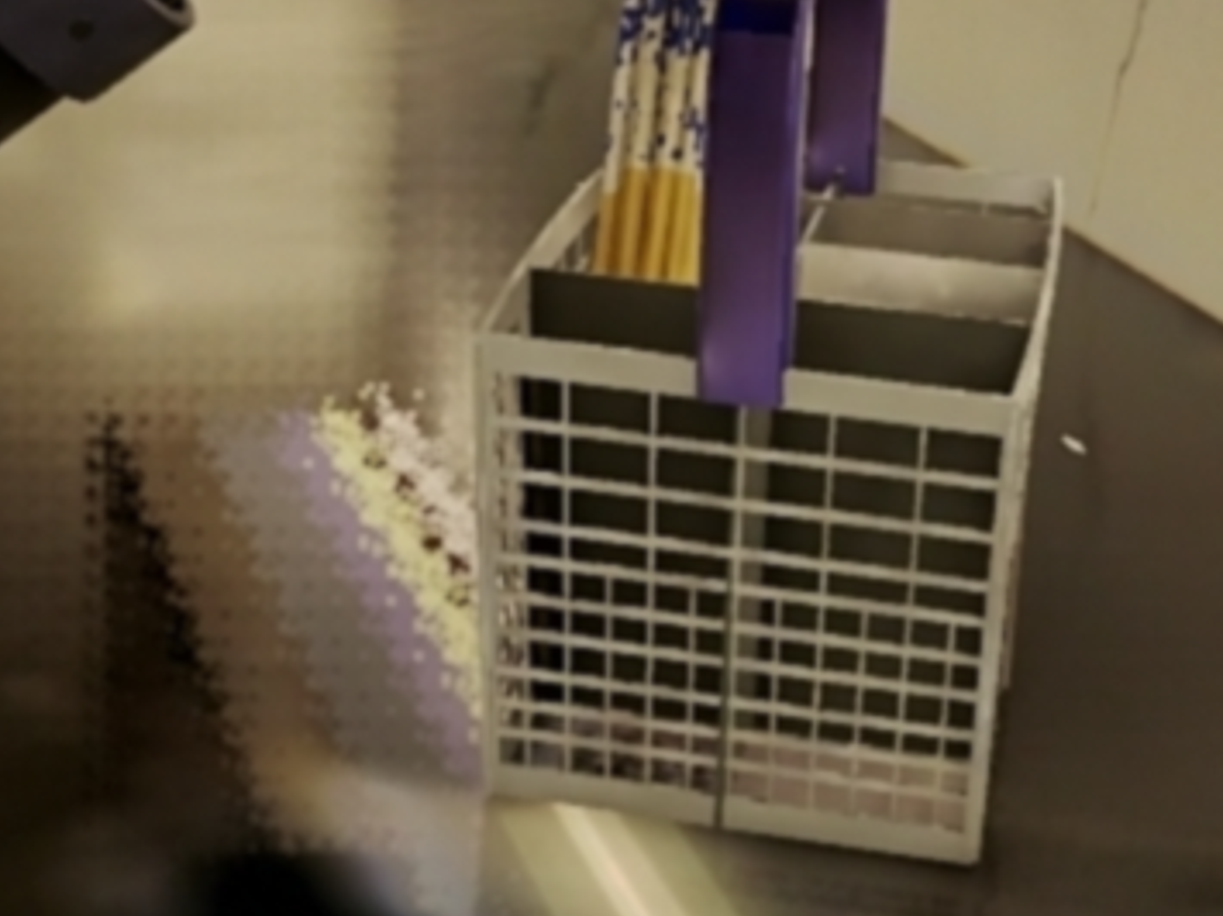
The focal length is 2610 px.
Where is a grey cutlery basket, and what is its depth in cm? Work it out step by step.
Position in the image: (752, 556)
Opposite edges: (482, 324), (1036, 389)
Size in pixels = sqrt((1036 - 482)^2 + (389 - 324)^2) = 558 px
Actual size ≈ 13.8 cm
Distance = focal length * actual size / size in pixels = 2610 * 13.8 / 558 = 64.5 cm
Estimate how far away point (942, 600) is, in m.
0.690
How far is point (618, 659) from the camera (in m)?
0.713
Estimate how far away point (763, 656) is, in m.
0.704
